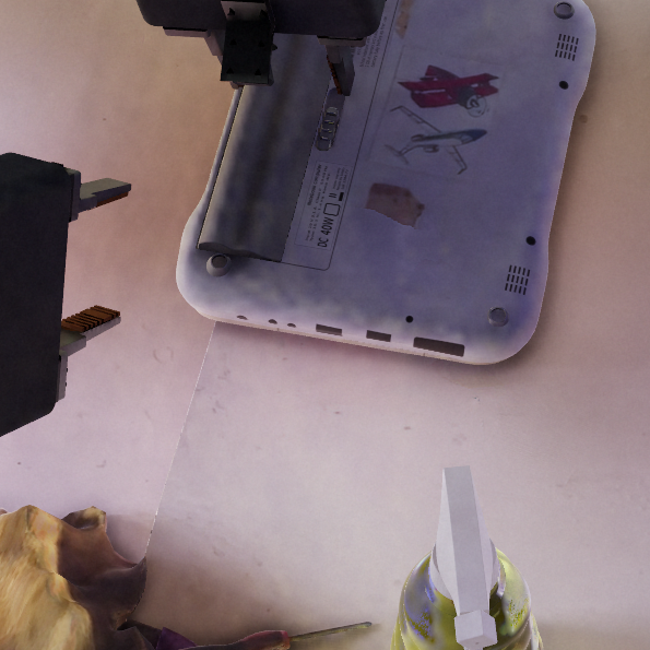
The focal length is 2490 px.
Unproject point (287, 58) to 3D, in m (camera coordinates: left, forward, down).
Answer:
(0.022, 1.485, -0.159)

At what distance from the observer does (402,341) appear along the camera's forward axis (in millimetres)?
1406

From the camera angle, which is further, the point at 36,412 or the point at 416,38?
the point at 416,38

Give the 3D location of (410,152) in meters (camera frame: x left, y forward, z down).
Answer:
(-0.050, 1.455, -0.101)

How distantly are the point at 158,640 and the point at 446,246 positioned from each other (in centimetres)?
27.6

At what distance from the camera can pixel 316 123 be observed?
1.466 m

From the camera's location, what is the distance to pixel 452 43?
1.492 metres

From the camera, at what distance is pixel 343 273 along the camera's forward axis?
1417 mm

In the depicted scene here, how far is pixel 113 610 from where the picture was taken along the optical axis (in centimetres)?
135.2

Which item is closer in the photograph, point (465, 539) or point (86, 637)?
point (465, 539)

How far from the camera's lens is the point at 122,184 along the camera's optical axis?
134.7 centimetres

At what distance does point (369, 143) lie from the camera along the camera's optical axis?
1.458m

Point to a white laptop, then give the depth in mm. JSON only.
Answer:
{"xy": [457, 224], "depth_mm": 1432}

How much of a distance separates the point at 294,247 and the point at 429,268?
79mm

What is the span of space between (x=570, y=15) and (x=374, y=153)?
156 millimetres

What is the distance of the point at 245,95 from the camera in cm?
147.0

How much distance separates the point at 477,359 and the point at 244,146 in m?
0.187

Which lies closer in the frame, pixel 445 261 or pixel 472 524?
pixel 472 524
